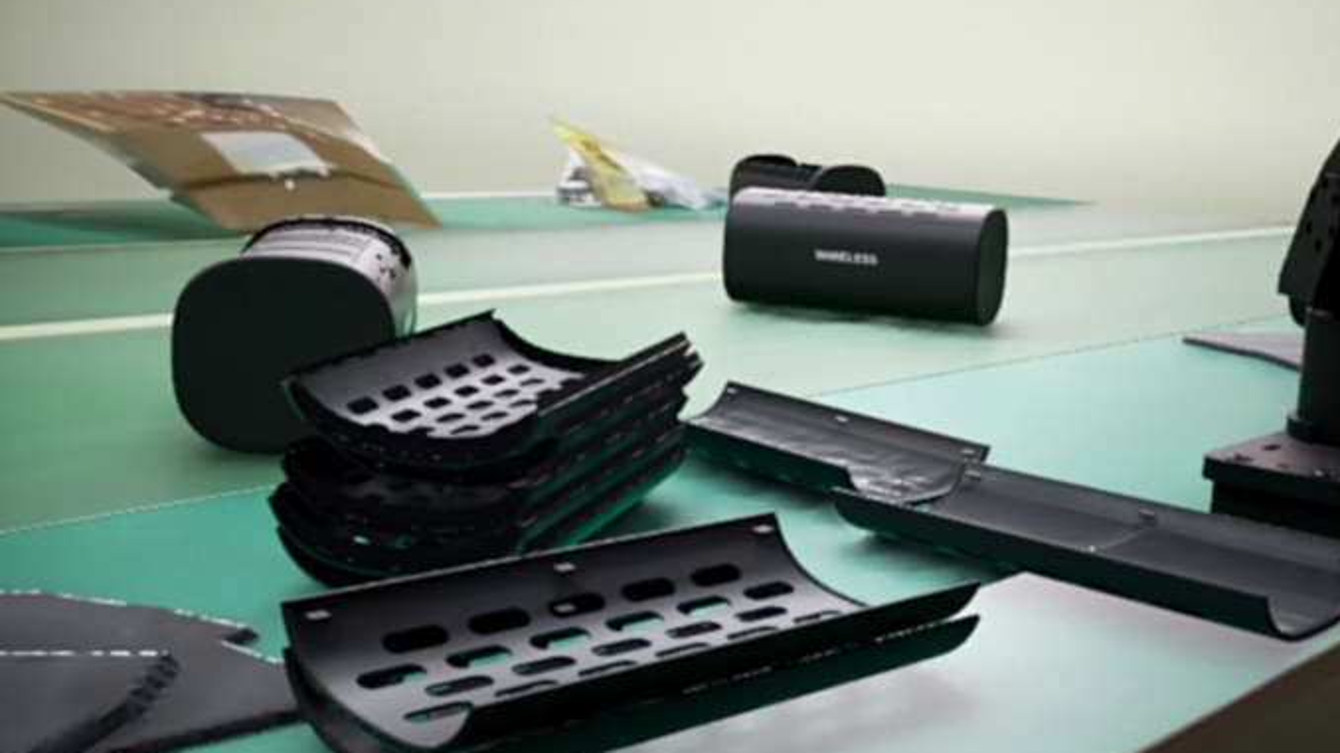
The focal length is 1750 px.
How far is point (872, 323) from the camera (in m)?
1.323
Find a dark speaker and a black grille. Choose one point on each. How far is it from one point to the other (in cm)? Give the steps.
Dark speaker: pixel (767, 228), depth ≈ 133.4 cm
Black grille: pixel (690, 712), depth ≈ 44.8 cm
Gap across the image ≈ 21.4 cm
Depth gap = 133.4 - 44.8 = 88.6 cm
Total distance = √(gap across the image² + depth gap²) = √(21.4² + 88.6²) = 91.1 cm
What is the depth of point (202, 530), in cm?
65.5
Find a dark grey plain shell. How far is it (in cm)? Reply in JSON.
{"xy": [1054, 538], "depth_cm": 68.7}
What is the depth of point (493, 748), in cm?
40.2
